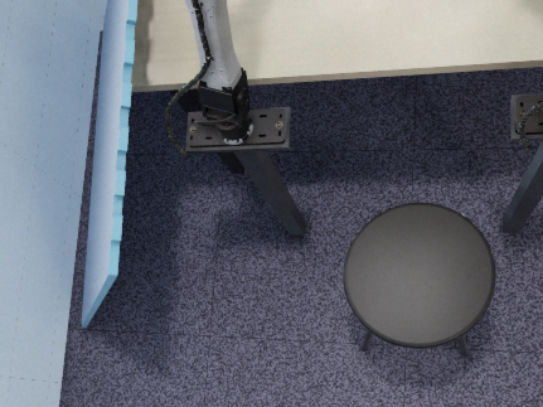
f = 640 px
Of the round stool at (420, 247) and the blue foam mat at (120, 134), the one sitting further away is the round stool.
The image puts pixel (378, 149) at a depth of 2.02 m.
Of pixel (489, 343) and pixel (450, 296), the one nearer the lens is pixel (450, 296).
The z-distance from the camera to pixel (187, 67) is 1.37 m.
Of the pair pixel (440, 211) and pixel (107, 272), the one farther out is pixel (440, 211).
The distance separating the round stool at (420, 247) and pixel (440, 211) is roughly 0.10 m.
